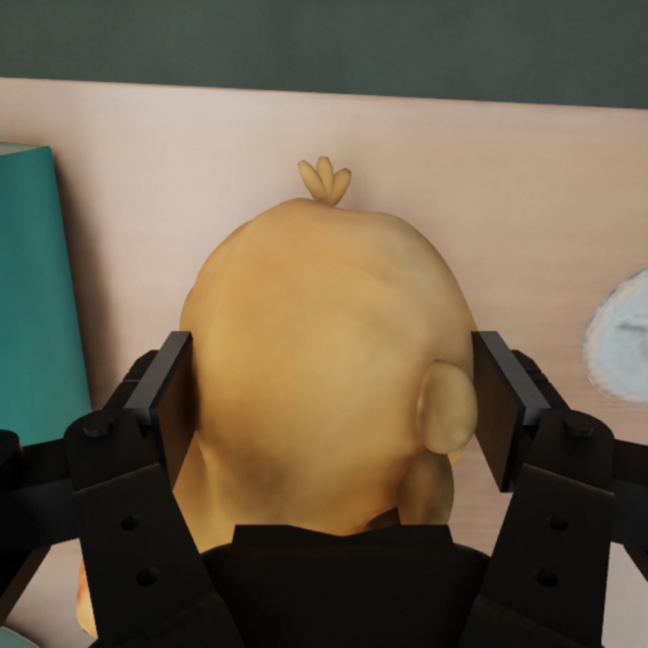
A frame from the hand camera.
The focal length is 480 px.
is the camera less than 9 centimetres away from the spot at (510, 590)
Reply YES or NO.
YES
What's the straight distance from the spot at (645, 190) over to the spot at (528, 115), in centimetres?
About 5.9 centimetres
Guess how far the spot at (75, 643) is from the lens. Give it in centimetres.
About 31.7 centimetres
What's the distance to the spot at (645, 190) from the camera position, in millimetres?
About 195 millimetres
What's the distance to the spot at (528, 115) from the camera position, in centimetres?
About 18.4 centimetres
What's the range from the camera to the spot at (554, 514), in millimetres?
About 63 millimetres
